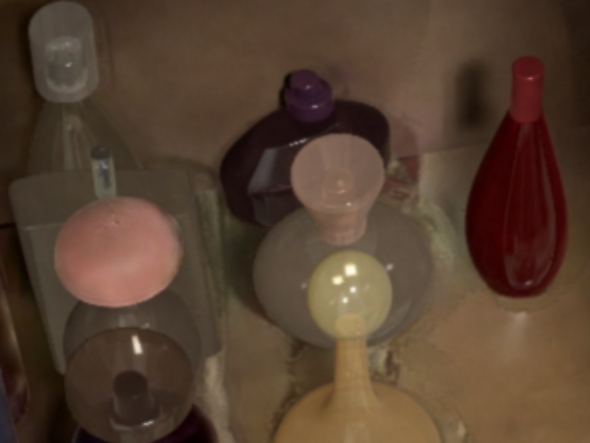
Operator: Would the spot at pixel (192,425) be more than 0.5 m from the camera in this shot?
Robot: Yes.
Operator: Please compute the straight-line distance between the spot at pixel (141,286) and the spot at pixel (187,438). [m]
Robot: Roughly 0.065 m.
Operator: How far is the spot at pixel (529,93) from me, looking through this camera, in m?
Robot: Roughly 1.026 m.
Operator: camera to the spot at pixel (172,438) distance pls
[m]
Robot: Roughly 0.968 m.
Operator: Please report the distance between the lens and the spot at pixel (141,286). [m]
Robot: Roughly 0.960 m.
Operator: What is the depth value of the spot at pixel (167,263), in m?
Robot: Roughly 0.965 m.
